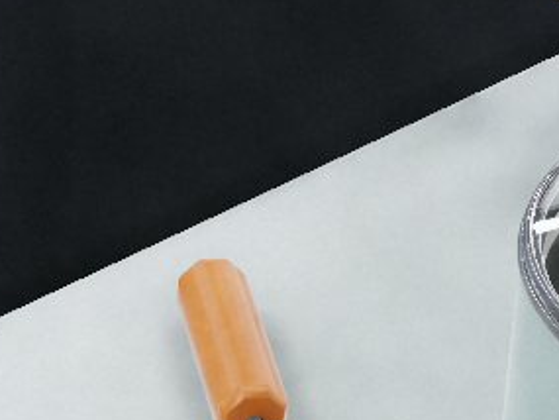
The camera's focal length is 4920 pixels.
Along the viewing direction, how far away is the surface at (491, 67)?

2.01 meters.

What depth does the camera see the hook @ (240, 338) at?

1.53 meters.

is the surface at (436, 4) more distant from the lens than the surface at (306, 246)
(yes/no)

Yes.

What's the camera's distance to the surface at (28, 165)?

1.83 meters.

Next: the surface at (4, 71) or the surface at (236, 367), which is closer to the camera?

The surface at (236, 367).

